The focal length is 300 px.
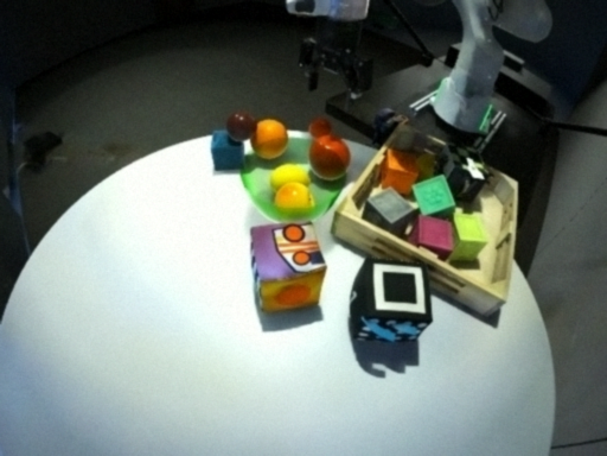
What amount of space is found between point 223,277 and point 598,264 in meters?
1.433

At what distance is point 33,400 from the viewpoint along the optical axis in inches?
9.94

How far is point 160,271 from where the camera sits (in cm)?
40.2

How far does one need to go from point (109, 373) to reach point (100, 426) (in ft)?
0.245

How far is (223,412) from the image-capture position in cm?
29.7

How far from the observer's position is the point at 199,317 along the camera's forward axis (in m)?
0.367

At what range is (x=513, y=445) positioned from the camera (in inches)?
10.39

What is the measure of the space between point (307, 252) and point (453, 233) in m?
0.237

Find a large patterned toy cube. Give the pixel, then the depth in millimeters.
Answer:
(391, 304), 308 millimeters

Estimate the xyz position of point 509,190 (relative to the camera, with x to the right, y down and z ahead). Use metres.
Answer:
(0.408, -0.074, 0.502)

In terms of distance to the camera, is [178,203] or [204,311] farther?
[178,203]

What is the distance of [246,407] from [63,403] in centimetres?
25.7

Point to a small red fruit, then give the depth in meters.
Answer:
(323, 125), 0.570 meters

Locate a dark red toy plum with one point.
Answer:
(240, 128)

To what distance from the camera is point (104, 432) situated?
25.5cm

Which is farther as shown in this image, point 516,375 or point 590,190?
point 590,190

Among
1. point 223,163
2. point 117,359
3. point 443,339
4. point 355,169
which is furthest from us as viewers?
point 355,169

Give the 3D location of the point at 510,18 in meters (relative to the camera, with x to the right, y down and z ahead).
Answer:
(0.431, -0.436, 0.417)

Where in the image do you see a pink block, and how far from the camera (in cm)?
[422,230], 40.3 cm

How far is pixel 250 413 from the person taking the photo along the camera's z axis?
0.982ft

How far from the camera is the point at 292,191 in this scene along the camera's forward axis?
16.43 inches
